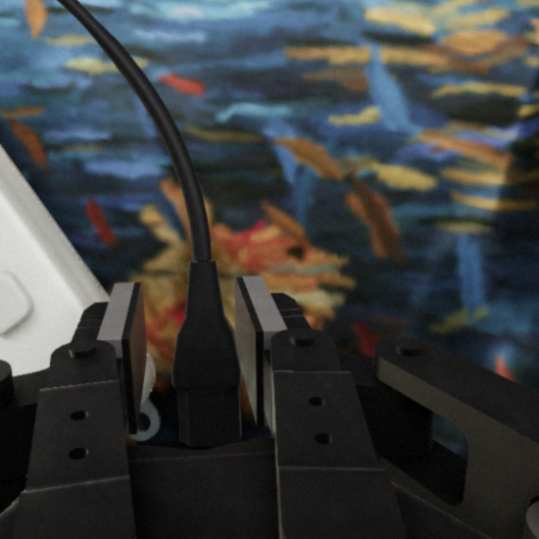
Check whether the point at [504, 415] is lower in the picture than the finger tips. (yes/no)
Yes.
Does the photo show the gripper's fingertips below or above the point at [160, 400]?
In the photo, the gripper's fingertips are above the point at [160, 400].
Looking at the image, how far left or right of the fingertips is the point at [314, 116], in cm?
Best guess: 3.9cm to the right.
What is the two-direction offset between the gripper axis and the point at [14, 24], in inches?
You'd move 2.2in to the left and 3.0in up.
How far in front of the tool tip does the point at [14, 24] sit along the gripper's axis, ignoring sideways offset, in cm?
Approximately 7.2cm.
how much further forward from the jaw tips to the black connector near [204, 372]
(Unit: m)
Approximately 0.021m.
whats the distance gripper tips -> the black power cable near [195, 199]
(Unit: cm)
4.6cm from the fingertips.
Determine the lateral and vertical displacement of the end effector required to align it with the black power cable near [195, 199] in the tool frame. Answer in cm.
Shift 0.3cm to the right and 2.4cm up.
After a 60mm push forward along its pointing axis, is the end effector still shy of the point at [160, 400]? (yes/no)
No
